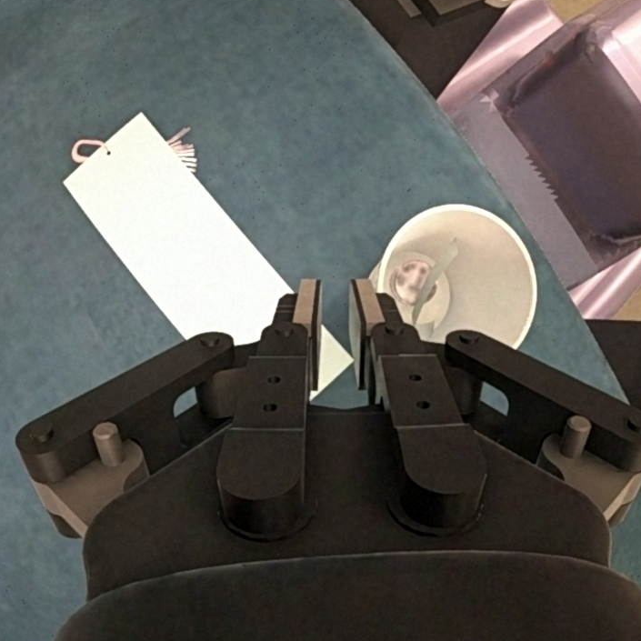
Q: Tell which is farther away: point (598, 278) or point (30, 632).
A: point (598, 278)
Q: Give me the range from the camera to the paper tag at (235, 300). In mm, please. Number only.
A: 276
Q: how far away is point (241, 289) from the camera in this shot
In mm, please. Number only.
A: 277
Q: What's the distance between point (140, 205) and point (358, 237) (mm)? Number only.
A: 139
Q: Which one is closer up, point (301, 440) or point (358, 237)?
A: point (301, 440)
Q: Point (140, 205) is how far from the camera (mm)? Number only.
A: 268
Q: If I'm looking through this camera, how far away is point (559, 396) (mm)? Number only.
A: 87
